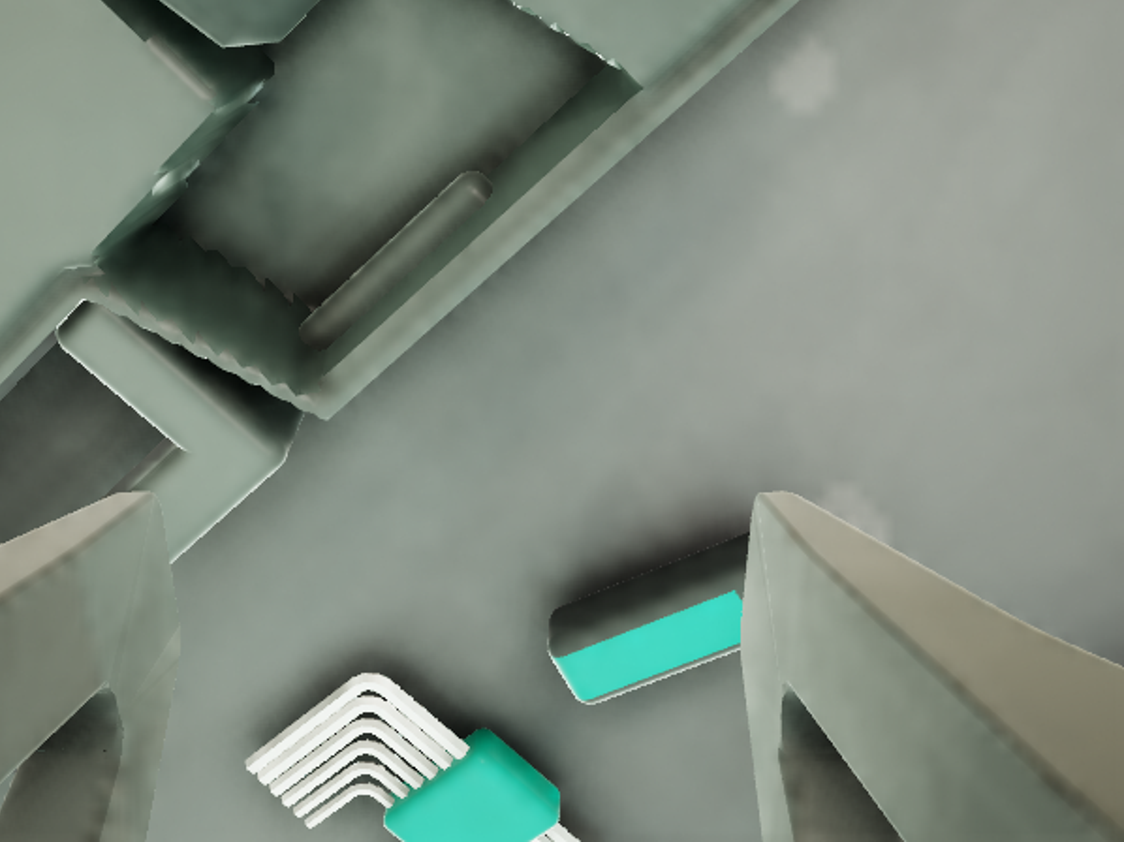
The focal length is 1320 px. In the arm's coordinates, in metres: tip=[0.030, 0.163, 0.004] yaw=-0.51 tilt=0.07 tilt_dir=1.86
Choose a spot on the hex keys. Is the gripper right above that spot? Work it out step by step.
Hex keys: pixel (485, 773)
Where the gripper would land: (510, 249)
Error right in the picture ≈ -0.005 m
Error up in the picture ≈ -0.096 m
Picture right, in the arm's axes = (cos(yaw), sin(yaw)) = (cos(-0.51), sin(-0.51)) = (0.873, -0.488)
Picture up, in the arm's axes = (-sin(yaw), cos(yaw)) = (0.488, 0.873)
Move = error right × picture right + error up × picture up = -0.005 × (0.873, -0.488) + (-0.096) × (0.488, 0.873) = (-0.051, -0.081) m
New position = tip + move = (0.030, 0.163) + (-0.051, -0.081) = (-0.021, 0.082) m
Length of the move = √((-0.051)² + (-0.081)²) = 0.096 m
Lined up (within 0.02 m)? 0.096 ≥ 0.02, so no
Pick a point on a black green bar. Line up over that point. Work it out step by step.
Black green bar: pixel (585, 634)
Where the gripper would land: (510, 249)
Error right in the picture ≈ 0.011 m
Error up in the picture ≈ -0.066 m
Picture right, in the arm's axes = (cos(yaw), sin(yaw)) = (cos(-0.51), sin(-0.51)) = (0.873, -0.488)
Picture up, in the arm's axes = (-sin(yaw), cos(yaw)) = (0.488, 0.873)
Move = error right × picture right + error up × picture up = 0.011 × (0.873, -0.488) + (-0.066) × (0.488, 0.873) = (-0.023, -0.063) m
New position = tip + move = (0.030, 0.163) + (-0.023, -0.063) = (0.007, 0.100) m
Length of the move = √((-0.023)² + (-0.063)²) = 0.067 m
Lined up to begin with (within 0.02 m)? 0.067 ≥ 0.02, so no
